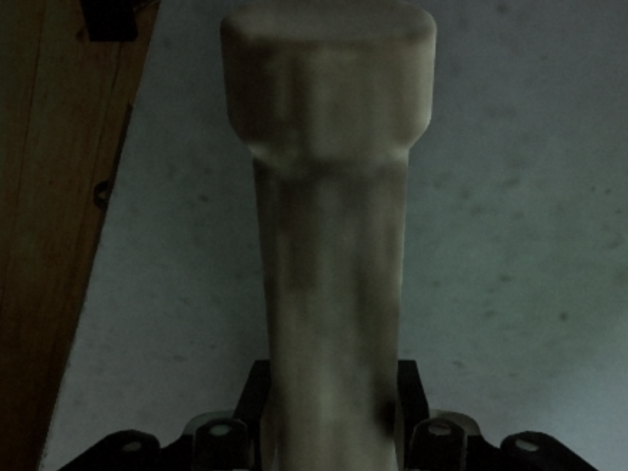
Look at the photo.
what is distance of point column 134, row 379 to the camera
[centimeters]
Looks like 22.6 cm.
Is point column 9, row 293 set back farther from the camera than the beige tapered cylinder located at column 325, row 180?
Yes
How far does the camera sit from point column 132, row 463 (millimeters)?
I'd estimate 122 mm.
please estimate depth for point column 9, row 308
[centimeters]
It's 146.6 cm away.
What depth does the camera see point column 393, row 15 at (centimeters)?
10.9 cm.
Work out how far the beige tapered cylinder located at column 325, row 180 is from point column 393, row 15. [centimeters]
About 3.2 cm.
